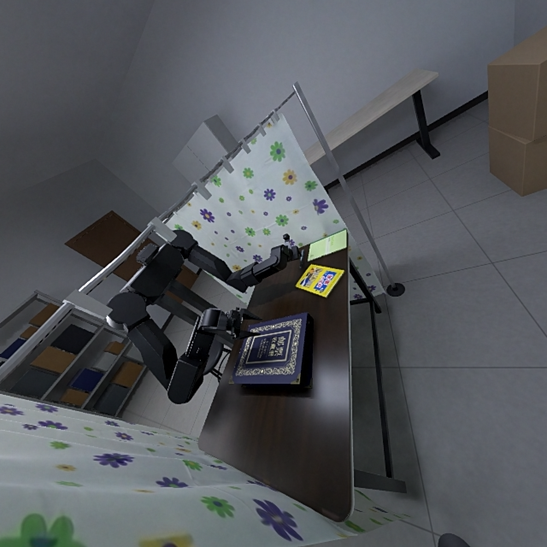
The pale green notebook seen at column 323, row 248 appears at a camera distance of 1.028 metres.
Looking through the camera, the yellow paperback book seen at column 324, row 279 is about 0.865 metres away.
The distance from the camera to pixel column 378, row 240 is 1.841 metres.
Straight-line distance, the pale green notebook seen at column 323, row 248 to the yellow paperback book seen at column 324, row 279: 0.234 metres.
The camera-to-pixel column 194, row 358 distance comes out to 0.712 metres.
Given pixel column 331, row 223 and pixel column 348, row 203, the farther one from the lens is pixel column 348, row 203.
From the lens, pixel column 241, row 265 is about 1.479 metres away.
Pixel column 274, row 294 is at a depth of 1.049 metres.
